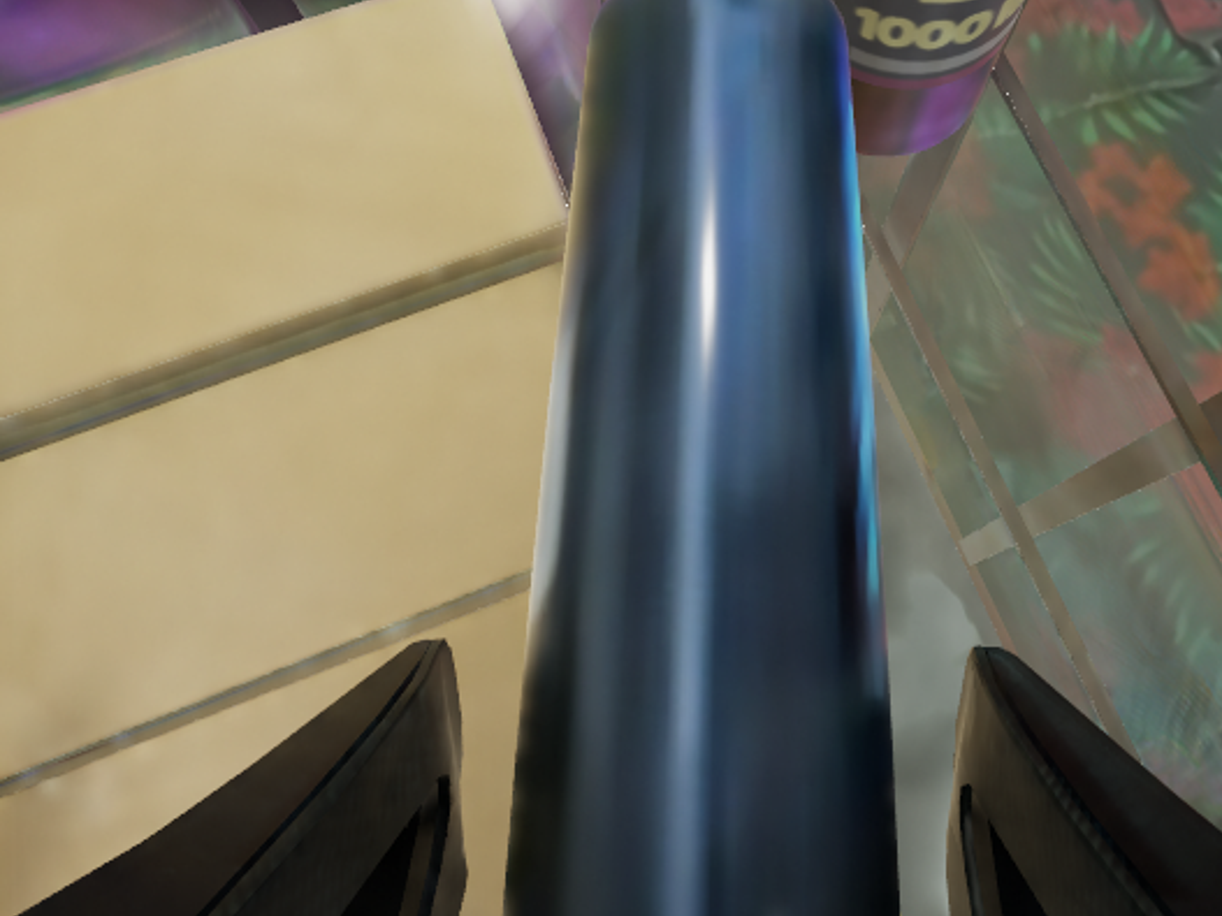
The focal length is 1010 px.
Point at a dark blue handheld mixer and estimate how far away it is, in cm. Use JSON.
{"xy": [719, 458], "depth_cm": 8.3}
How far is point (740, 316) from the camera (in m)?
0.087
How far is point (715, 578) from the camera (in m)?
0.080
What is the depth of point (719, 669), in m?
0.077
